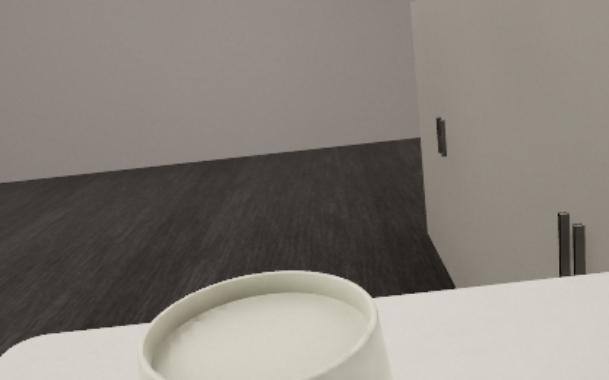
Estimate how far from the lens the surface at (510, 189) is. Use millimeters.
Roughly 1313 millimeters from the viewpoint.

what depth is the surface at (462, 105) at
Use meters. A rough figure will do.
1.69 meters.

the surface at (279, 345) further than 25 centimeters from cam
No.

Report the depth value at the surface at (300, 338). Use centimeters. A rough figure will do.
It's roughly 13 centimeters from the lens.

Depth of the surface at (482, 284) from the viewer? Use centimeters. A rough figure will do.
Maybe 170 centimeters.

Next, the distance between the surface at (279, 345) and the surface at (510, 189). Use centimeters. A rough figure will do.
The distance is about 128 centimeters.

